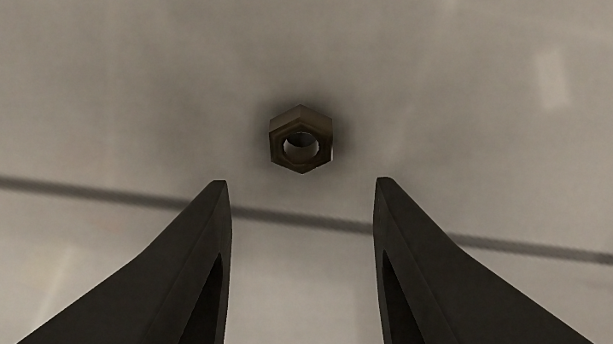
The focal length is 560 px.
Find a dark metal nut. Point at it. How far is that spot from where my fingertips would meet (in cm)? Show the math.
Where the fingertips would meet: pixel (302, 201), depth ≈ 11.7 cm
Dark metal nut: pixel (301, 158), depth ≈ 11.7 cm
Forward = object depth - fingertip depth = 11.7 - 11.7 = 0.0 cm
Right of the fingertips ≈ 0.0 cm
Down from the fingertips ≈ -0.9 cm
Straight-line distance = √(forward² + right² + down²) = √(0.0² + 0.0² + (-0.9)²) = 0.9 cm
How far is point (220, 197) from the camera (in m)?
0.105
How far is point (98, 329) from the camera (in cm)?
6.3
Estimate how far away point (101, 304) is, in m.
0.068
